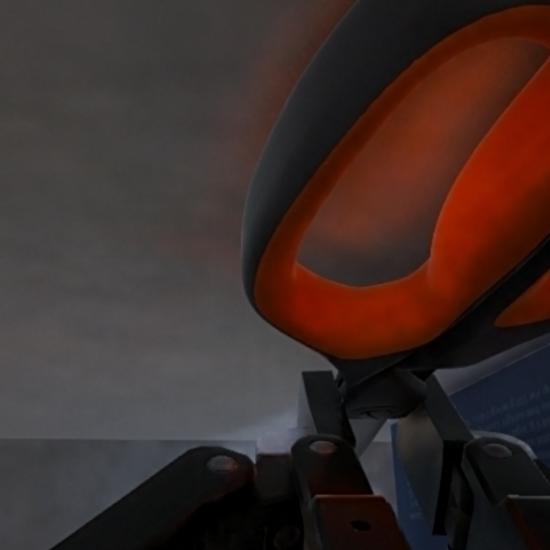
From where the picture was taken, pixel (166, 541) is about 99 millimetres away.
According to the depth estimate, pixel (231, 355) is 195 millimetres from the camera.
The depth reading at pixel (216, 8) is 84 millimetres.
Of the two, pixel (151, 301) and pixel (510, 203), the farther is pixel (151, 301).
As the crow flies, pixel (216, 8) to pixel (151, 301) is 86 millimetres.
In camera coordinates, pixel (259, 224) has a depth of 92 millimetres.
